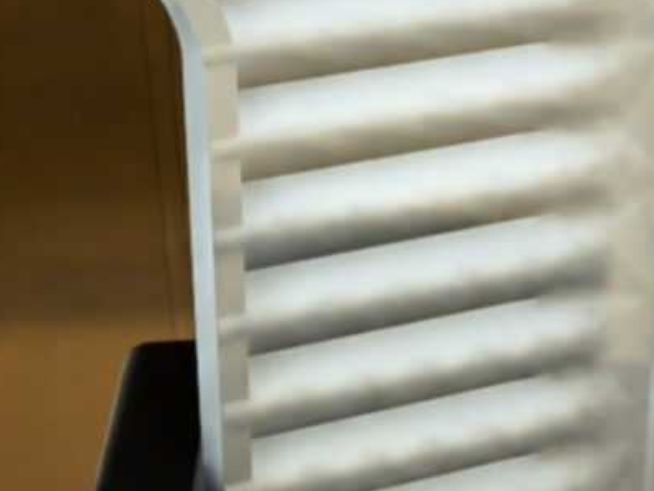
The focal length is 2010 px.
What's the z-distance of the surface at (404, 408) from the camera?
around 14.0 centimetres
What's the z-distance of the surface at (443, 166) from the camera?
around 13.3 centimetres
What's the z-distance of the surface at (344, 102) from the camera?
around 12.8 centimetres
What's the z-distance of the surface at (92, 198) from the camera?
around 55.7 centimetres
What's the z-distance of the surface at (416, 108) from the camera?
around 13.0 centimetres
